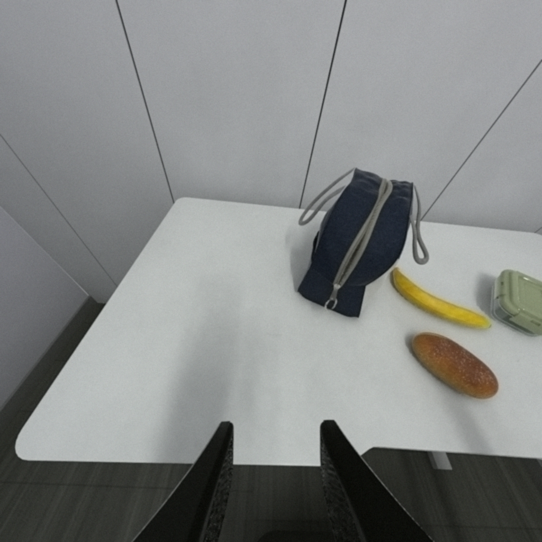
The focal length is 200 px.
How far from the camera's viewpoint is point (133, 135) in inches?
21.29

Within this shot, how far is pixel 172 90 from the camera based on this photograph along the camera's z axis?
0.47 m

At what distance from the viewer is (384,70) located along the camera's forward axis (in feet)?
1.42

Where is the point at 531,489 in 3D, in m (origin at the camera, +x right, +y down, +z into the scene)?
(1.055, 0.886, 0.812)

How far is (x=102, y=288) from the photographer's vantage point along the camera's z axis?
1.07 metres

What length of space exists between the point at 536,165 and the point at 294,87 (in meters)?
0.71

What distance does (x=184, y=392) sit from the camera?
0.29 m

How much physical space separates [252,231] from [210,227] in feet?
0.38

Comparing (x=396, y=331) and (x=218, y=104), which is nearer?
(x=396, y=331)

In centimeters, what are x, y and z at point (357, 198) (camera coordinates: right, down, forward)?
(12.6, -10.6, 29.3)

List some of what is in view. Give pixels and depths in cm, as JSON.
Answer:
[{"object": "lunch box", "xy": [495, 307], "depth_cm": 42.5}, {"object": "yellow banana", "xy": [429, 302], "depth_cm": 40.7}, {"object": "brown bread", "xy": [443, 362], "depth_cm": 31.6}, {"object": "dark blue lunch bag", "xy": [369, 249], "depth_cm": 28.4}]

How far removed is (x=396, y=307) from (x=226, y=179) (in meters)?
0.57

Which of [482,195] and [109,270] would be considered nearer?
[482,195]

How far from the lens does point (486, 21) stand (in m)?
0.38

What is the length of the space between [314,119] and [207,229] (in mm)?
387

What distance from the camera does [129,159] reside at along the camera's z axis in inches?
23.06

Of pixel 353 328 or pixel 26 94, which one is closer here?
pixel 353 328

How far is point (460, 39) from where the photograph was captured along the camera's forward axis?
39.8 centimetres
